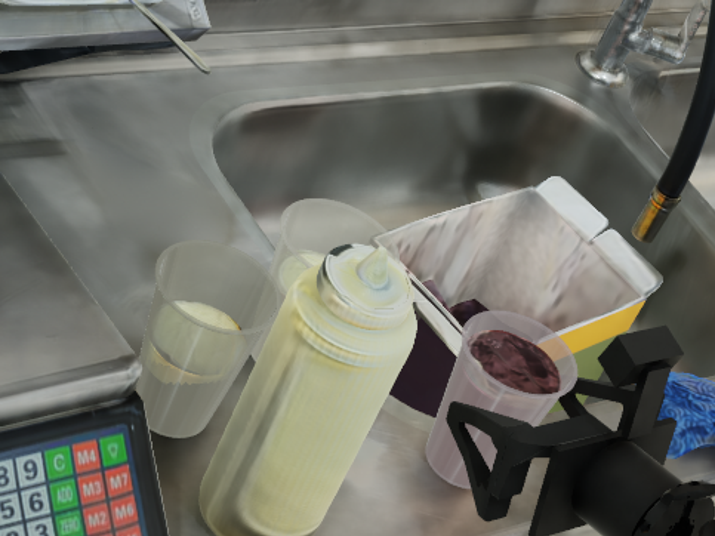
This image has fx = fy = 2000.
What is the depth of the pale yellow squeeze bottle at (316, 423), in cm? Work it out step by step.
Real size ≈ 7.5 cm
Edge pixels: (242, 390), (361, 444)
Size in the image = √((361 - 242)² + (444 - 390)²) = 131 px
Depth = focal length × real size / size in the image = 2000 × 7.5 / 131 = 114.5 cm
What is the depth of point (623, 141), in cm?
171.7
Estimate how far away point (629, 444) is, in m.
1.230
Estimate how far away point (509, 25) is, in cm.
175.6
